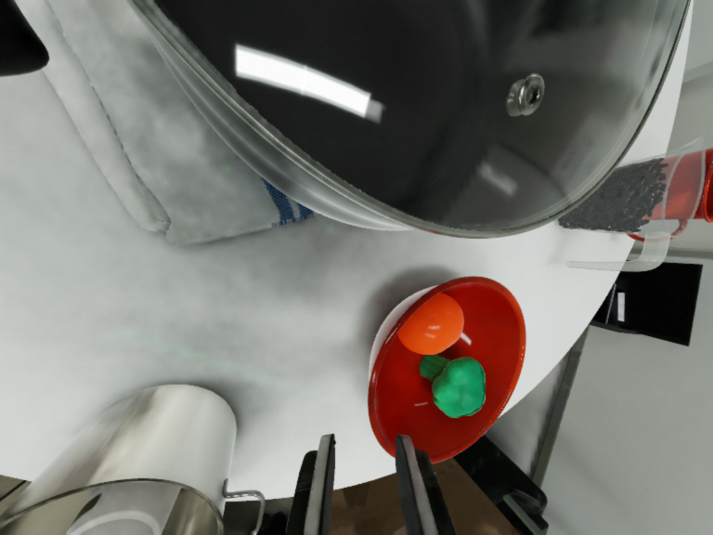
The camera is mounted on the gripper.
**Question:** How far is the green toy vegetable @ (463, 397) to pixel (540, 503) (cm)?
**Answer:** About 82.8 cm.

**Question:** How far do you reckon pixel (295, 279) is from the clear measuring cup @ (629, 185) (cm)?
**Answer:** Just about 32.3 cm.

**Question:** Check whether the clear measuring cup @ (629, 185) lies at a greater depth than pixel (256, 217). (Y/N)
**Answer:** Y.

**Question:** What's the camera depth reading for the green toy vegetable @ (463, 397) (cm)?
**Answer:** I'd say 17.6 cm.

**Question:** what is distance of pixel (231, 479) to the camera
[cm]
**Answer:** It's 17.4 cm away.

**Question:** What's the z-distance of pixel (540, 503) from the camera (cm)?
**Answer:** Close to 60.6 cm.

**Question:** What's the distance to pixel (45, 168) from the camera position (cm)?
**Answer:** Estimated at 11.1 cm.

